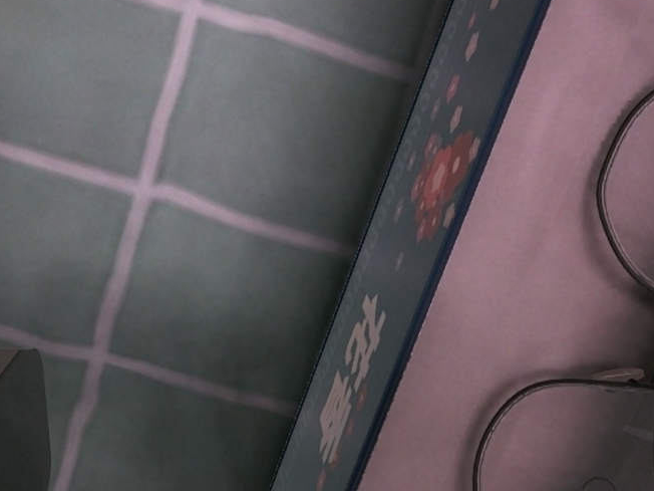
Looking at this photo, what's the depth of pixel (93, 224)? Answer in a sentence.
I'd say 21.6cm.
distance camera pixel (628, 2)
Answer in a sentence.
It's roughly 20.5cm from the lens.
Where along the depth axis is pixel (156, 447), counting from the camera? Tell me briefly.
Roughly 23.2cm from the viewpoint.
